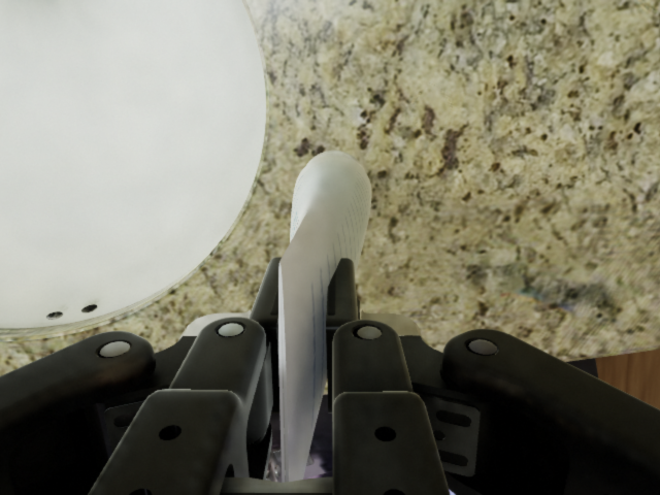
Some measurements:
The white squeeze tube near (337,223) is more remote from the camera than the point at (358,333) by four centimetres.
Of the point at (310,273) and the point at (40,420), the shallower in depth is the point at (40,420).
Of the pair the point at (84,401) and the point at (125,480), the one farther out is the point at (84,401).
The point at (31,438) and the white squeeze tube near (337,223) sit about eight centimetres from each other.
Looking through the camera, the point at (464,354) is about eight centimetres away.
